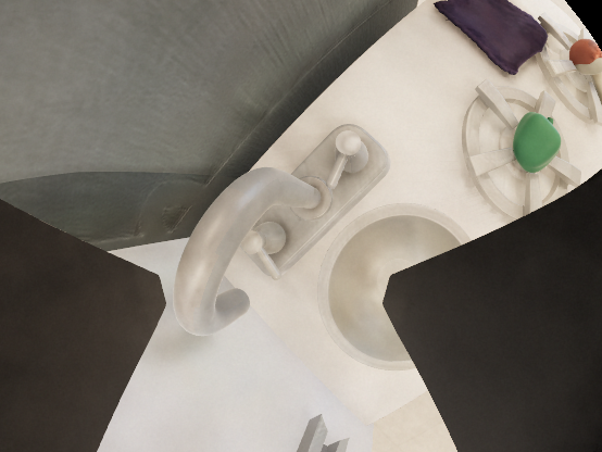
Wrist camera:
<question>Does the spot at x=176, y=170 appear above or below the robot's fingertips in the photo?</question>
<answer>above</answer>
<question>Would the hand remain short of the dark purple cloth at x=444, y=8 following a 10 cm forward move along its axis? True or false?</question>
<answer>true</answer>
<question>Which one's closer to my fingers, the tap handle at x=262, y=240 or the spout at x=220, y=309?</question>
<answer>the spout</answer>
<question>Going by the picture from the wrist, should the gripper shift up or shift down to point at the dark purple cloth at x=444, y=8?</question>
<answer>up</answer>
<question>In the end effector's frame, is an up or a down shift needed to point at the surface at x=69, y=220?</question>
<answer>down</answer>
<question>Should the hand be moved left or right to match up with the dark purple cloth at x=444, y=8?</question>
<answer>right</answer>
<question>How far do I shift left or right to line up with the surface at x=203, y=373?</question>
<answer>left 4.7 cm</answer>
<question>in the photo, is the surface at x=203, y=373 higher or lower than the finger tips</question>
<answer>lower</answer>
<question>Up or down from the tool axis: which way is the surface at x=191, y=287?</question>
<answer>down</answer>
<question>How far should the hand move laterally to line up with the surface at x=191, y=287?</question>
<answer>left 3.1 cm</answer>
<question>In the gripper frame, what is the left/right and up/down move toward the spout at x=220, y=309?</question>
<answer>left 2.8 cm; down 4.4 cm</answer>
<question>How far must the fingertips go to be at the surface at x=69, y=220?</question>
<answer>20.1 cm</answer>
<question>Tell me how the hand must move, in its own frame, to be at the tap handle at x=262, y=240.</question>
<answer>left 0.6 cm; down 3.7 cm; forward 11.4 cm</answer>
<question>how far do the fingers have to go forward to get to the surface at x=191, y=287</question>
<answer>1.7 cm</answer>
